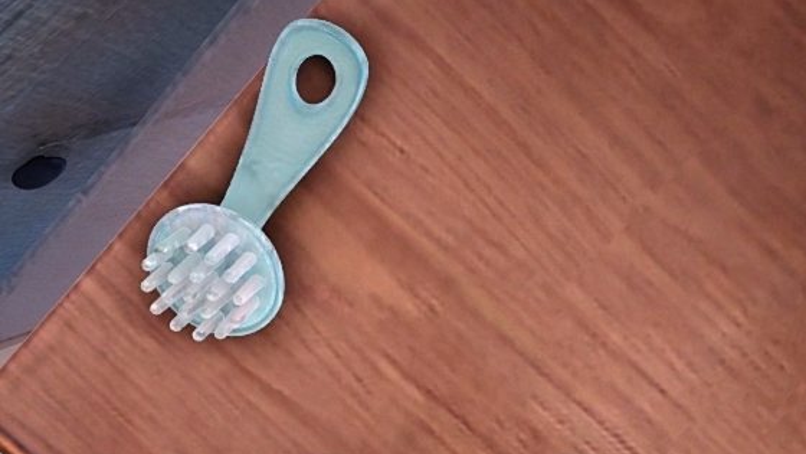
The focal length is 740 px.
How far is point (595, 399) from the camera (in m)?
0.231
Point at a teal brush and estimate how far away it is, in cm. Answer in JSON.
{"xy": [213, 294], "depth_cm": 20.0}
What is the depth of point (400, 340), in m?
0.230
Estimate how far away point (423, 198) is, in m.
0.223
